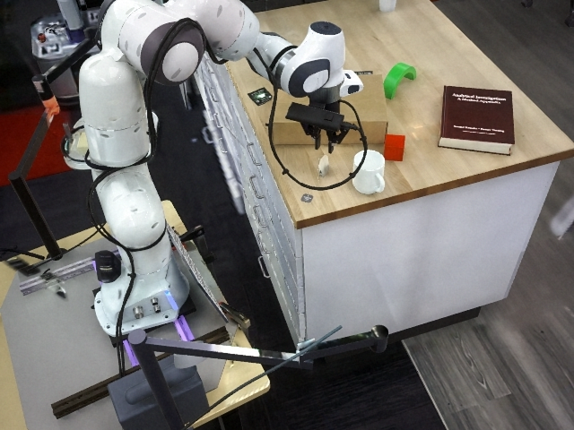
Q: How long would a straight line from the spot at (93, 103) to the dark red book seen at (474, 107) be?
(1) 213cm
(2) 748cm
(3) 113cm
(4) 399cm
A: 3
Q: How far away from the viewer does the dark red book seen at (474, 107) sit?
(1) 58cm
(2) 34cm
(3) 172cm
(4) 100cm
A: 3
Q: Find the depth of the green arch block seen at (403, 70).
(1) 372cm
(2) 769cm
(3) 180cm
(4) 1586cm
A: 3
Q: Which object has the greater depth, the spot at (160, 175) or the spot at (487, 257)?
(1) the spot at (160, 175)
(2) the spot at (487, 257)
A: 1
Q: The spot at (93, 103) vs the spot at (528, 262), which is nearer the lens?
(1) the spot at (528, 262)
(2) the spot at (93, 103)
A: 2
Q: Give an estimate of the distance between the spot at (206, 148) and the green arch block seen at (403, 70).
(1) 15cm
(2) 69cm
(3) 33cm
(4) 146cm
A: 4
Q: is the spot at (206, 148) further away than 100cm from cam
(1) No
(2) Yes
A: 2
Q: What depth does the camera see the spot at (471, 400) at?
(1) 100cm
(2) 208cm
(3) 430cm
A: 2
